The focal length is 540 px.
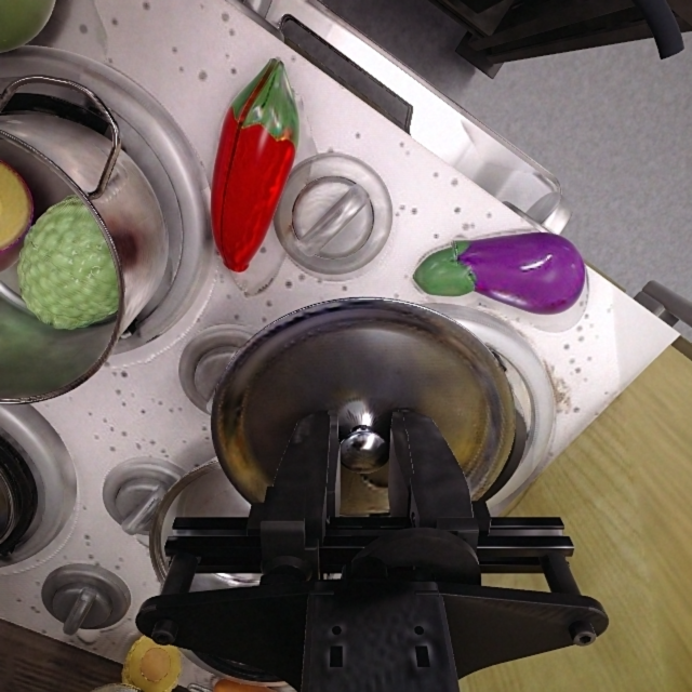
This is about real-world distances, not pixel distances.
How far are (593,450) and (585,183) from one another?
598mm

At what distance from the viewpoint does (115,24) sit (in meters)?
0.212

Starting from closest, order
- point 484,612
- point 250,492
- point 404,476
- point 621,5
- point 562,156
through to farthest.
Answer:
point 484,612 < point 404,476 < point 250,492 < point 621,5 < point 562,156

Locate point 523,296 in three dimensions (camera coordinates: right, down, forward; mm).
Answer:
(80, -22, 245)

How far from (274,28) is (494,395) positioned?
20.6cm

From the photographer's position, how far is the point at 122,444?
296 millimetres

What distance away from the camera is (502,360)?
0.886 feet

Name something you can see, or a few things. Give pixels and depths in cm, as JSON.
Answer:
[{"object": "stove knob", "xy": [75, 596], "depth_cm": 32.8}, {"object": "red chili pepper", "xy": [216, 218], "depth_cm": 22.2}, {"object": "purple eggplant", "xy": [528, 265], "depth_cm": 23.9}]

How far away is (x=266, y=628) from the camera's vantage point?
11.9cm

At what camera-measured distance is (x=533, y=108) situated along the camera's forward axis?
72.4cm

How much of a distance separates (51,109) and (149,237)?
65 mm

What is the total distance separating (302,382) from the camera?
0.168 meters

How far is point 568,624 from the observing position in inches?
4.65

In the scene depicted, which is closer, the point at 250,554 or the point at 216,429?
the point at 250,554

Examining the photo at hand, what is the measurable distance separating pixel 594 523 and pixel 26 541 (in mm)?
305

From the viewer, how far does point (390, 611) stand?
0.109 meters

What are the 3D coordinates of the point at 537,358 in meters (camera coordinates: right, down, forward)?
(0.095, 0.006, 0.269)

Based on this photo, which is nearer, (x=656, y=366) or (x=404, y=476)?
(x=404, y=476)
